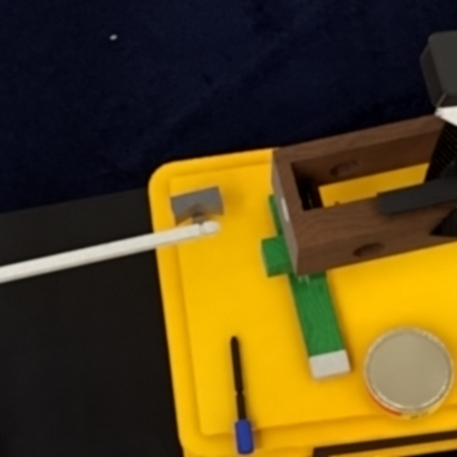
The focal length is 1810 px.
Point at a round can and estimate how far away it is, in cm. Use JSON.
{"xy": [400, 380], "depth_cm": 152.4}
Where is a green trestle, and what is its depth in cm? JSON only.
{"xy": [325, 360], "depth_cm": 154.9}
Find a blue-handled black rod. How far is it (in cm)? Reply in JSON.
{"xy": [243, 429], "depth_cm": 153.1}
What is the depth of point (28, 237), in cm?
175.3
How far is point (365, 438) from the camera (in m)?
1.548
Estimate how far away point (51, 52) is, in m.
1.828
